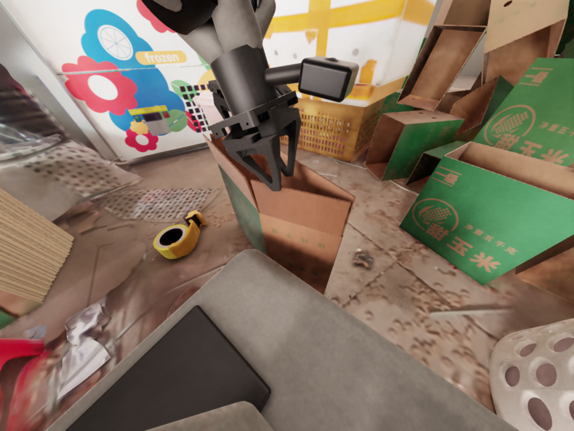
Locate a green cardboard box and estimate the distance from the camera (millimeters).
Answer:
(529, 201), 339 millimeters

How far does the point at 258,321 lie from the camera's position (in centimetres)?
23.4

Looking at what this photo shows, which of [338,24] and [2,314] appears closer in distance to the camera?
[2,314]

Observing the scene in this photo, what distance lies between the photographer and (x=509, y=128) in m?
0.53

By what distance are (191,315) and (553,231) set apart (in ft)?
2.21

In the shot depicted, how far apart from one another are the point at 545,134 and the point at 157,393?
1.00 meters

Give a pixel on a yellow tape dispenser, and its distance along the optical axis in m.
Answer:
(176, 230), 0.580 m

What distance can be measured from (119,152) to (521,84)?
168.0cm

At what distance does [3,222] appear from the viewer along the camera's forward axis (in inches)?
17.49

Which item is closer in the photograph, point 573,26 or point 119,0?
point 119,0

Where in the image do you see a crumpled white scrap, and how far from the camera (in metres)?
(90, 360), 0.367 metres

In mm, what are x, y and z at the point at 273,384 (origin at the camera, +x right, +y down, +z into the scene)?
(-15, 192, 190)

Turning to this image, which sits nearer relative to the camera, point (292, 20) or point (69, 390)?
point (69, 390)

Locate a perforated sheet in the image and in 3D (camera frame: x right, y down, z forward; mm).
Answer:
[119, 201], at (-730, -60, 728)

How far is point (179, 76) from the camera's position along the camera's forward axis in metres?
0.87

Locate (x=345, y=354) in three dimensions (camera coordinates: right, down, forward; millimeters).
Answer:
(72, 171, 207)

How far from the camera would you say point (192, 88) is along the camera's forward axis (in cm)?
92.7

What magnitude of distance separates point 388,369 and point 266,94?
334mm

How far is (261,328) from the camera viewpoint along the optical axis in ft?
0.75

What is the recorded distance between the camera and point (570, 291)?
1.360 feet

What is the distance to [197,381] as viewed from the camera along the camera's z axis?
188 millimetres
